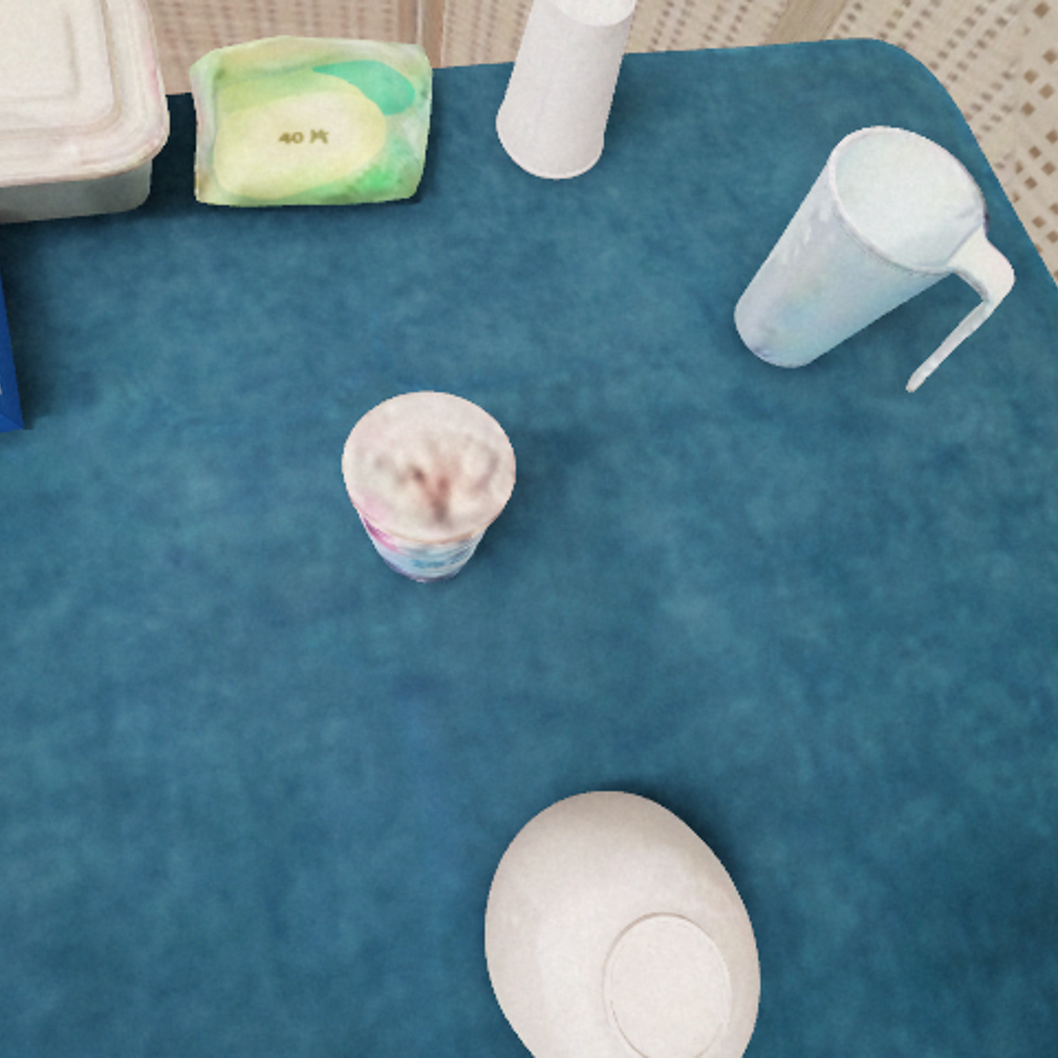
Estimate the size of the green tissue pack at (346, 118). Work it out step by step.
Physical span ≈ 13.1 cm
Edges: (198, 122), (429, 117)
Span in pixels = √((429 - 198)² + (122 - 117)²) = 231 px
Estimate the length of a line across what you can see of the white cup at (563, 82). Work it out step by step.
Physical span ≈ 5.9 cm
Edges: (513, 71), (612, 94)
Span in pixels = √((612 - 513)² + (94 - 71)²) = 102 px
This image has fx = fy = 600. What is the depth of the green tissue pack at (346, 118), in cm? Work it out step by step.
Depth = focal length · physical span / span in pixels = 600 · 13.1 / 231 = 34.0 cm
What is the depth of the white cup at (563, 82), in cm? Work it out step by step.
Depth = focal length · physical span / span in pixels = 600 · 5.9 / 102 = 34.7 cm
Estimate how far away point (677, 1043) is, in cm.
21.3
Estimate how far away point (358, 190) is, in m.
0.335
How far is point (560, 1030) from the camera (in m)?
0.218
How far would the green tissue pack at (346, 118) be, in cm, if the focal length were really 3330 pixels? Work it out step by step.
Depth = focal length · physical span / span in pixels = 3330 · 13.1 / 231 = 188.8 cm
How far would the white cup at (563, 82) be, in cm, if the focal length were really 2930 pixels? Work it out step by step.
Depth = focal length · physical span / span in pixels = 2930 · 5.9 / 102 = 169.5 cm
